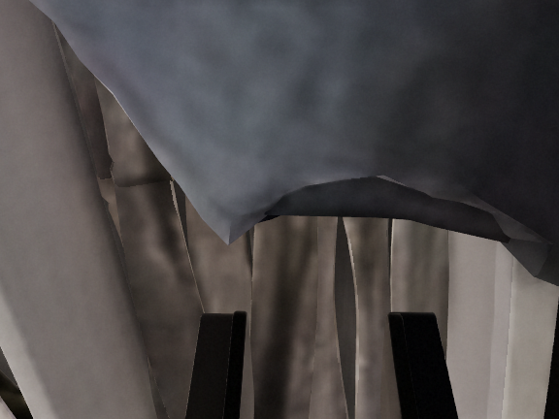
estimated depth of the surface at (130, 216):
6.1in
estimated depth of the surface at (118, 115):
5.5in
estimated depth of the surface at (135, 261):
6.4in
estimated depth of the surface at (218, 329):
4.0in
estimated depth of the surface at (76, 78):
5.6in
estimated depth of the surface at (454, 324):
6.5in
